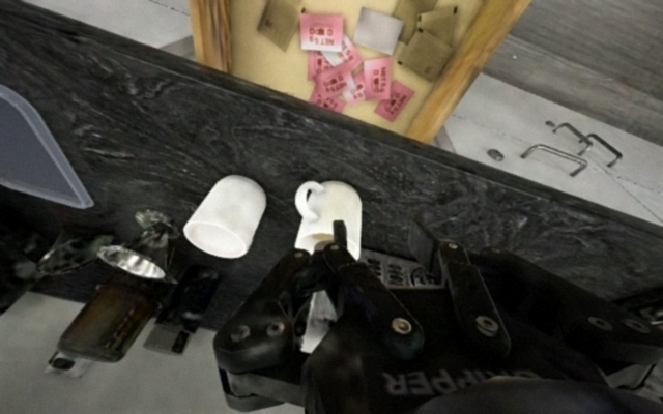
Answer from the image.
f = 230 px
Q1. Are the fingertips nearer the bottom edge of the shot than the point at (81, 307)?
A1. Nope

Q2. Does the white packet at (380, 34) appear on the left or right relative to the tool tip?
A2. Right

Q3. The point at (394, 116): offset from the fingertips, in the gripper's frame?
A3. 3.0 inches to the right; 3.5 inches up; 10.3 inches forward

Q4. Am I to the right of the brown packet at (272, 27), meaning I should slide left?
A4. Yep

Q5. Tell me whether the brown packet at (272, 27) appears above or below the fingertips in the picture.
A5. Above

